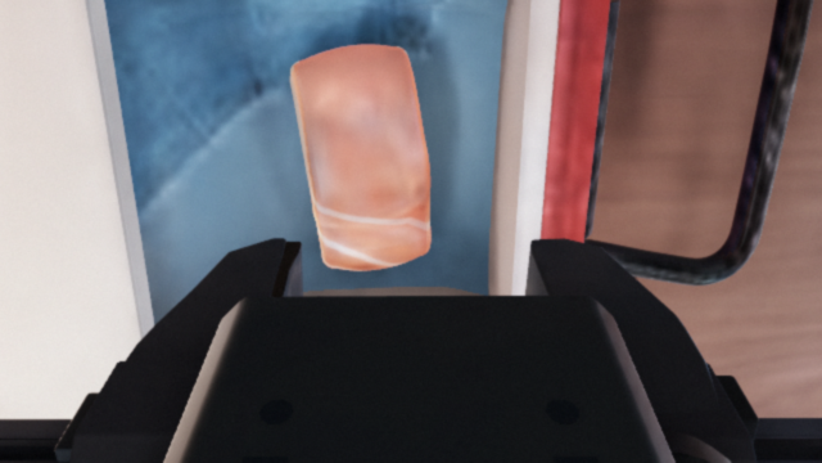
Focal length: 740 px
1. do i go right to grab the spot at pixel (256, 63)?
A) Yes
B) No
B) No
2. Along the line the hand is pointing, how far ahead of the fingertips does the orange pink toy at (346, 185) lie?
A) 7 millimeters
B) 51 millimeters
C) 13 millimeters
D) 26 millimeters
B) 51 millimeters
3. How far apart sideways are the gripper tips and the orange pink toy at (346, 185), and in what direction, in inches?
0.6 inches to the left
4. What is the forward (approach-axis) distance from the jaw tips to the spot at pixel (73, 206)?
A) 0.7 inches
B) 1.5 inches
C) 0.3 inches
A) 0.7 inches
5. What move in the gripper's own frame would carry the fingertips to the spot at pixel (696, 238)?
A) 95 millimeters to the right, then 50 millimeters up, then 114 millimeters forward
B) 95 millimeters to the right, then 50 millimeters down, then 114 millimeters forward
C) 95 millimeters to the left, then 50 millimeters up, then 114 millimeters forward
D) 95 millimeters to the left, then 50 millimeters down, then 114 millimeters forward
B) 95 millimeters to the right, then 50 millimeters down, then 114 millimeters forward
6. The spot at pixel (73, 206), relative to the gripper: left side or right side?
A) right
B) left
B) left
